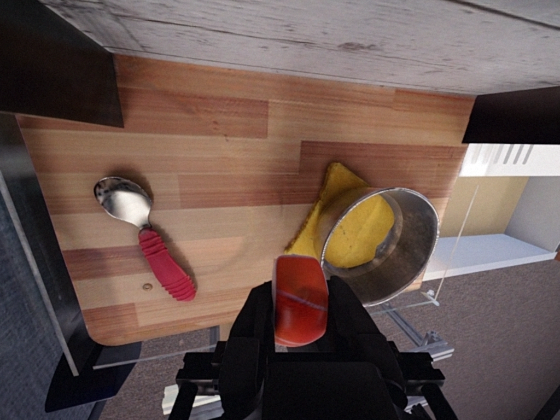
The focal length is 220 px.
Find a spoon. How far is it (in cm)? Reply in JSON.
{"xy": [118, 203], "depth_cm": 16.7}
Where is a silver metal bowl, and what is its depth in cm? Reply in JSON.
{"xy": [390, 258], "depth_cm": 23.8}
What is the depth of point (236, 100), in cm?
16.8
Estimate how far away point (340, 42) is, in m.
0.103
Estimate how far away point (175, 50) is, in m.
0.125
